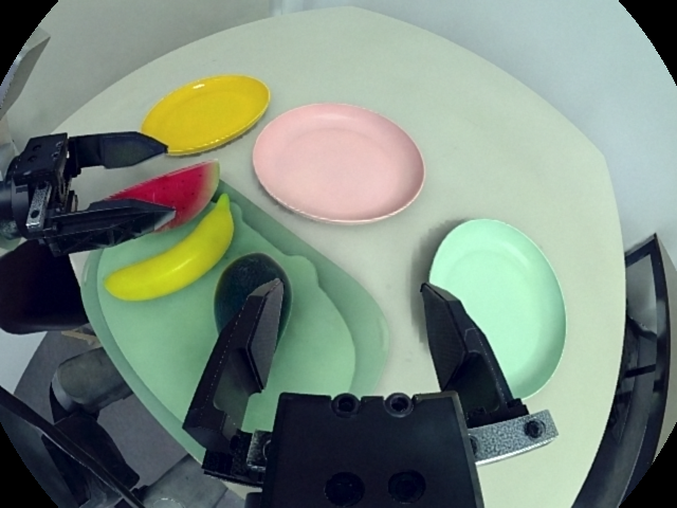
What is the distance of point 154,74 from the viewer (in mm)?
382

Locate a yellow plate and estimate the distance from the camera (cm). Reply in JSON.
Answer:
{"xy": [200, 102], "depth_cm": 32.4}

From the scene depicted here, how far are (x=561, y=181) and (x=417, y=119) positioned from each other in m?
0.33

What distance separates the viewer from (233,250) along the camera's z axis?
0.740 feet

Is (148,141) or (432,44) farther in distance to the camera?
(432,44)

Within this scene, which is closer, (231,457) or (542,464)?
(231,457)

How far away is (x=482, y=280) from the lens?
24.5cm

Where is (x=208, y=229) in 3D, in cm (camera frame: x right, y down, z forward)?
(-10.8, -2.1, 19.8)

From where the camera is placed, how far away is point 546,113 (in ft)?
1.74

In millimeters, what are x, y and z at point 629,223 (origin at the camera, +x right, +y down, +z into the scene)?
(1217, -126, 584)

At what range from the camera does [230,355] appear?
70 millimetres

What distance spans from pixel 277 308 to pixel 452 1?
3.648 ft

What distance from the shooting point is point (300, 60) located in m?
0.42

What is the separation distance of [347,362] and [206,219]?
16.8cm

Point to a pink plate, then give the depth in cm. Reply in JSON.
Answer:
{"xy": [383, 164], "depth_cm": 29.8}

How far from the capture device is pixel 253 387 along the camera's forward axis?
0.08 metres

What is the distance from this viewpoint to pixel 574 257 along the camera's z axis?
0.954 ft

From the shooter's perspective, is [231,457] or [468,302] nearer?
[231,457]

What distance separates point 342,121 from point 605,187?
0.74 metres

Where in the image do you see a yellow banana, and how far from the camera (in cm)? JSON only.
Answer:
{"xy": [178, 268], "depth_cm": 18.1}
